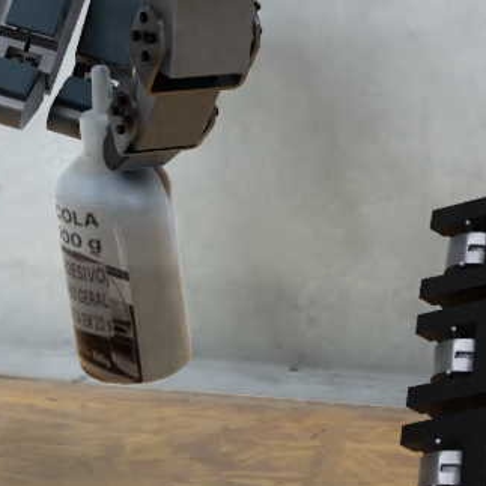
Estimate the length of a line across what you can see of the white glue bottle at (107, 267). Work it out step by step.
Real size ≈ 4.9 cm
Edge pixels: (64, 273), (180, 259)
Size in the image = √((180 - 64)² + (273 - 259)²) = 117 px
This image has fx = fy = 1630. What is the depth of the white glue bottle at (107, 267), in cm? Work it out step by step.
Depth = focal length × real size / size in the image = 1630 × 4.9 / 117 = 68.3 cm
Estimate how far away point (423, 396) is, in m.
0.425
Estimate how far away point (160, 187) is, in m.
0.671
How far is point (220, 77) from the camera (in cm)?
61.6
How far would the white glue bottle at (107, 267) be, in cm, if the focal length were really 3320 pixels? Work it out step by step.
Depth = focal length × real size / size in the image = 3320 × 4.9 / 117 = 139.0 cm
